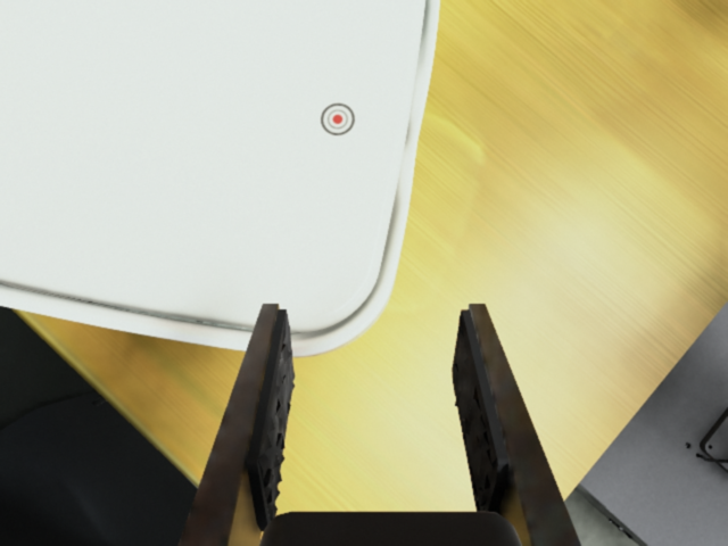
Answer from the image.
Query: Report the depth value at the spot at column 201, row 25. Tell me briefly.
Result: Roughly 24.4cm.
Query: What's the distance between the spot at column 250, row 506 and the spot at column 618, row 215? Tell me briefly.
Result: 53.6cm
Query: Distance of the spot at column 696, row 255 from the lens? Tell me briefly.
Result: 53.6cm, roughly.
Query: I need the actual distance from the spot at column 382, row 35 to the spot at column 201, row 25, not the on-screen one. Tell me briefly.
Result: Around 8.4cm.
Query: What's the depth of the spot at column 382, row 35 in this frame? Tell me briefly.
Result: Around 24.1cm.
Query: For this image, determine the depth of the spot at column 405, row 420. Tell me briefly.
Result: 51.4cm.
Query: Depth of the spot at column 618, row 215 from the viewer? Tell me briefly.
Result: Close to 54.0cm.
